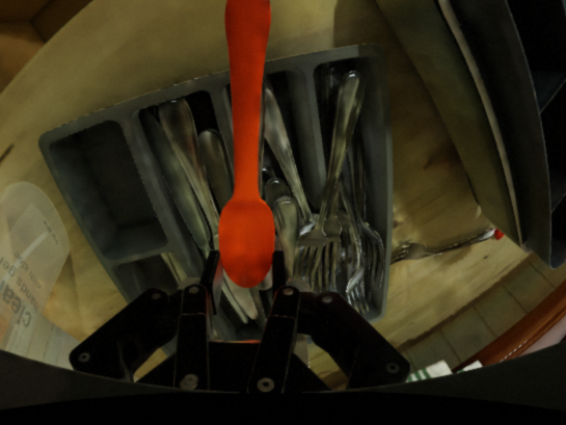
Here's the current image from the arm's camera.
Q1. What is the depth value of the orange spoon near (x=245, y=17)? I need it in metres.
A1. 0.132 meters

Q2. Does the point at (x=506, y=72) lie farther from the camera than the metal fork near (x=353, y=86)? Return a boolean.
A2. false

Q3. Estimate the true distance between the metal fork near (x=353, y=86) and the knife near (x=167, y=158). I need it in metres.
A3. 0.146 meters

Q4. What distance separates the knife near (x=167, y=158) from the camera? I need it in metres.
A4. 0.230 meters

